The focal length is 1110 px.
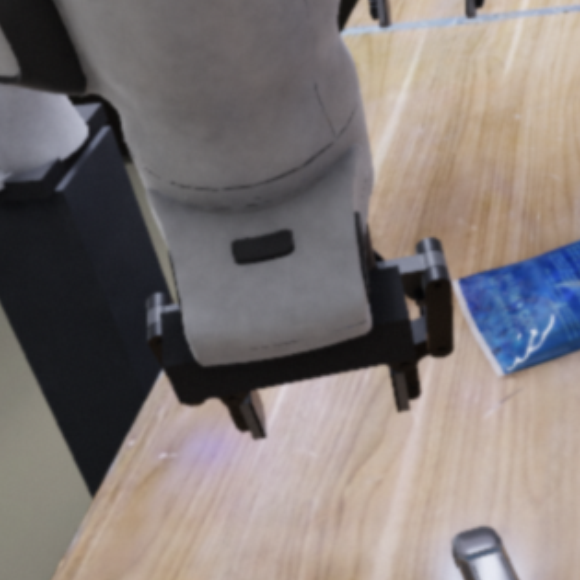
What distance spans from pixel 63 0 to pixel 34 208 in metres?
0.88

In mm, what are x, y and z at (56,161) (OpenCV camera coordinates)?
(-249, -137, 1194)

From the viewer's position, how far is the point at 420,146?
108.1 cm

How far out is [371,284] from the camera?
404 mm

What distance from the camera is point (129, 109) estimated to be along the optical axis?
379mm

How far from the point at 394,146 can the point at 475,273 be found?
0.24m

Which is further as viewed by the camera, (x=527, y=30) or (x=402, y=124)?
(x=527, y=30)

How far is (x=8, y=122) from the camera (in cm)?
116.5

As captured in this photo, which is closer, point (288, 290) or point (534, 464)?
point (288, 290)

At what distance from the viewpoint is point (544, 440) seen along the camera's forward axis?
720 millimetres

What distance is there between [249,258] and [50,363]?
1015 millimetres

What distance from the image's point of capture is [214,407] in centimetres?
82.5

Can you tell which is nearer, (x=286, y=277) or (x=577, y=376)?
(x=286, y=277)

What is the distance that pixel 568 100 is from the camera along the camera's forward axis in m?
1.09

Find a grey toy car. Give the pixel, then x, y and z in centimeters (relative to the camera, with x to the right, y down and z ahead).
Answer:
[485, 549], at (11.3, 15.0, 63.6)

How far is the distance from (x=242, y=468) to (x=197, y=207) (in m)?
0.40

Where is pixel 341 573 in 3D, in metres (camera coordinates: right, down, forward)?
(0.031, 0.172, 0.667)

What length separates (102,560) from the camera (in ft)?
2.37
